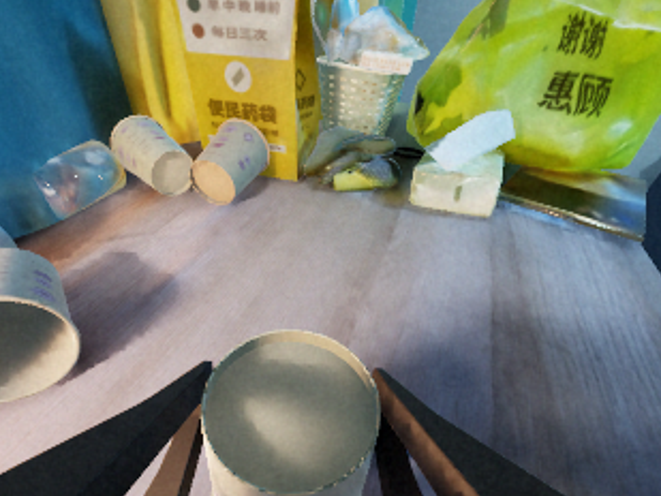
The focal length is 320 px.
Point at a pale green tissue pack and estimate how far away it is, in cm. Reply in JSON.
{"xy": [460, 157], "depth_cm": 34.7}
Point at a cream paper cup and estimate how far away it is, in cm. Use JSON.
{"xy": [287, 424], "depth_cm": 10.0}
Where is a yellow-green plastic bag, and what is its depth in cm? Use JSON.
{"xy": [578, 20], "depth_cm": 33.8}
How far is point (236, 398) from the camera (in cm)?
10.6
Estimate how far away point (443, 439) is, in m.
0.067
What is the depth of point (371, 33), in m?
0.407
